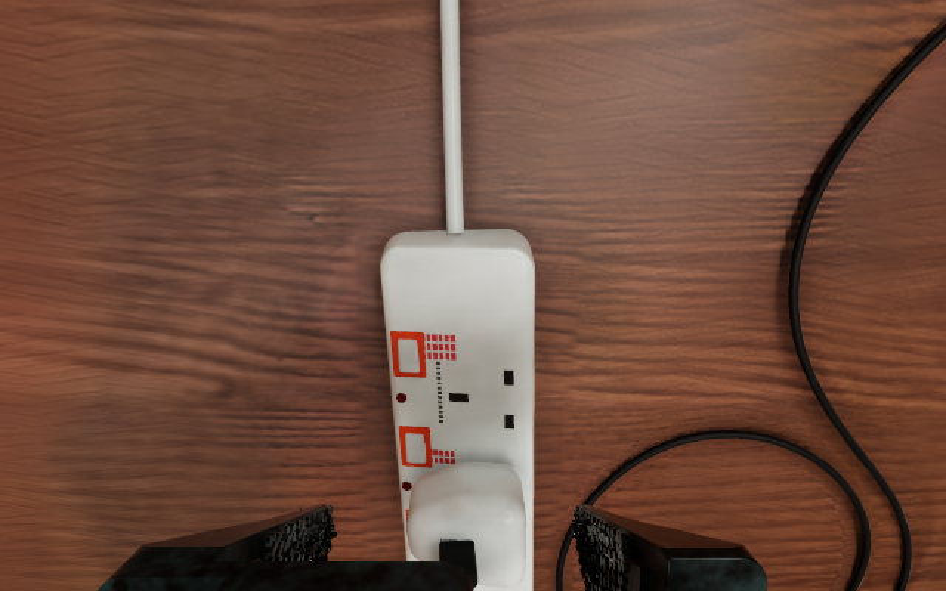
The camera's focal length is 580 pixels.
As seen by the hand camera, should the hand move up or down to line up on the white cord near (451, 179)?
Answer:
up
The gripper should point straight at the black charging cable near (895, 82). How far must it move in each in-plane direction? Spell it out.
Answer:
right: seventeen centimetres and up: fifteen centimetres
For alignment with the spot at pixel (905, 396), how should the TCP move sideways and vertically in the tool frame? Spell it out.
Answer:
right: twenty-two centimetres and up: one centimetre
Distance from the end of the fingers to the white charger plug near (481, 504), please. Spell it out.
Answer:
four centimetres
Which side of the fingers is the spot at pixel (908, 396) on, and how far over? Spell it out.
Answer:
right: twenty-two centimetres
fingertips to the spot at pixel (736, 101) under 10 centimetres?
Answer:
no
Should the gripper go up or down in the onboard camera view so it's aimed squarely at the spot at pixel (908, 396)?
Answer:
up
